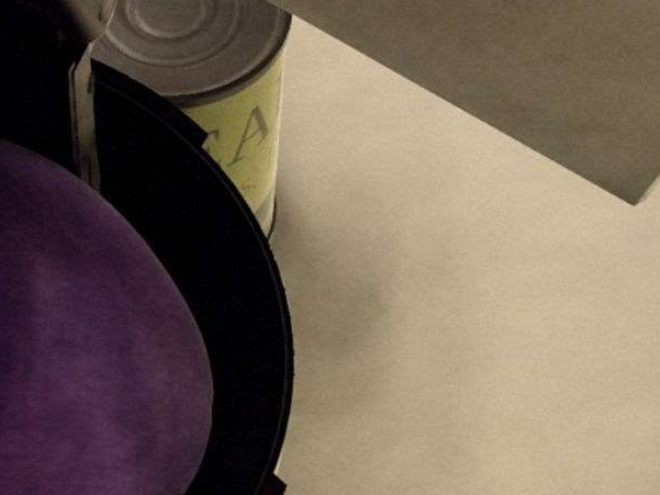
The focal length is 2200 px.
[request] Measured from the camera, is pixel (569, 274) farther than pixel (334, 23)?
(A) Yes
(B) No
[reply] (A)
[request] What's the depth to pixel (333, 262)?
(A) 28.8 cm
(B) 43.1 cm
(C) 19.3 cm
[reply] (B)
[request] depth of pixel (651, 352)
(A) 192.3 cm
(B) 90.3 cm
(C) 42.4 cm
[reply] (C)
